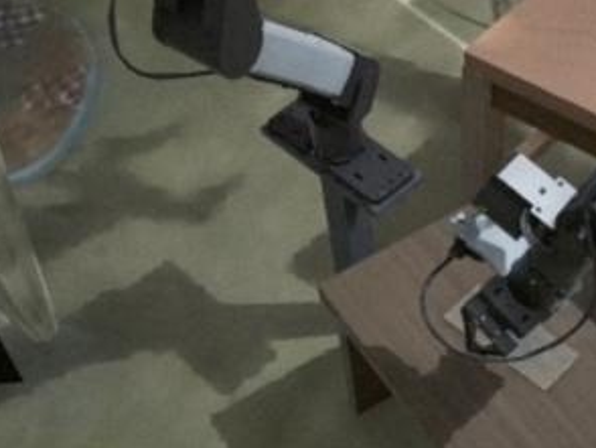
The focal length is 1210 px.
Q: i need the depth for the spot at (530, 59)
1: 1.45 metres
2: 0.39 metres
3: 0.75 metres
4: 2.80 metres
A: 1
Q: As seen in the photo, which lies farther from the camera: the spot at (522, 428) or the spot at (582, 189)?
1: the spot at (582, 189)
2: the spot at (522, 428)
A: 2
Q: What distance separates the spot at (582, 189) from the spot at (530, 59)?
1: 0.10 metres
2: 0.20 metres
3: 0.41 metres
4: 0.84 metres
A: 3
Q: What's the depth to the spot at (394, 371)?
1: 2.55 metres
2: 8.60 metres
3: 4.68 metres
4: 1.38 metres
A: 4
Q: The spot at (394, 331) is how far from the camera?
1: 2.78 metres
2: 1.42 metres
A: 2
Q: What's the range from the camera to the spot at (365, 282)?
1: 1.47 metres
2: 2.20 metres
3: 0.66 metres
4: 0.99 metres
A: 1
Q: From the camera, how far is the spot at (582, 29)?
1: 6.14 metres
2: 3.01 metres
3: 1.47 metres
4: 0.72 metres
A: 3
